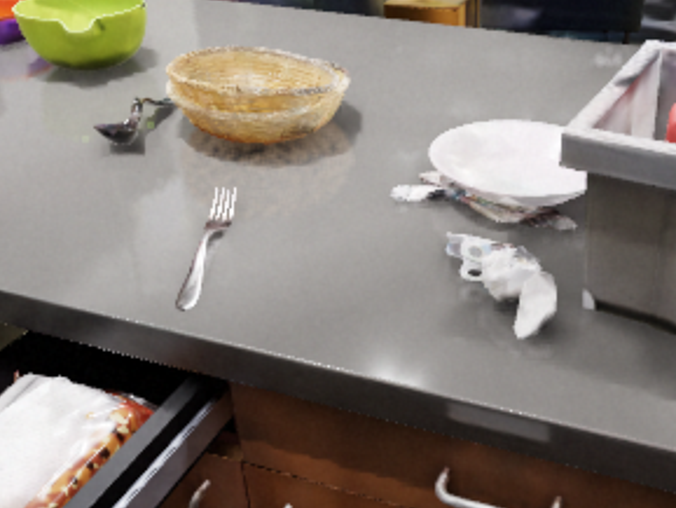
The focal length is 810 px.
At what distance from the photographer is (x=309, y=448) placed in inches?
29.21

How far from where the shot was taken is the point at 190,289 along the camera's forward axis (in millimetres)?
757

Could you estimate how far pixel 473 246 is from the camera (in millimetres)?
744

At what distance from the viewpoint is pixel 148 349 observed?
2.410ft

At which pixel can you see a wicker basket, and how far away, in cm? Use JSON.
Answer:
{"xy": [251, 76], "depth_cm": 114.6}

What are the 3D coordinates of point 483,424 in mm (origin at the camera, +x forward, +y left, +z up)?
(607, -112, -131)

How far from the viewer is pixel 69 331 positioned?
770mm

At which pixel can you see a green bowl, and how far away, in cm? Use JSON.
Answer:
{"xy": [69, 19], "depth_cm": 138.6}

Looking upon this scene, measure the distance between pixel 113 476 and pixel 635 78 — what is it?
55.1 cm

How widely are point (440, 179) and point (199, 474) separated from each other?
403mm

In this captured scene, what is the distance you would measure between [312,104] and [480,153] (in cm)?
21.1

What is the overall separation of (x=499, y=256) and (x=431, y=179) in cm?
24.1

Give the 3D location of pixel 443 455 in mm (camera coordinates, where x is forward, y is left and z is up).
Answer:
(672, -90, -169)

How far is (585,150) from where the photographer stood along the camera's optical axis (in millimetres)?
597

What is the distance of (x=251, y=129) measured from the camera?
996 mm

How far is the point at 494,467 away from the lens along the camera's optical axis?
653 millimetres
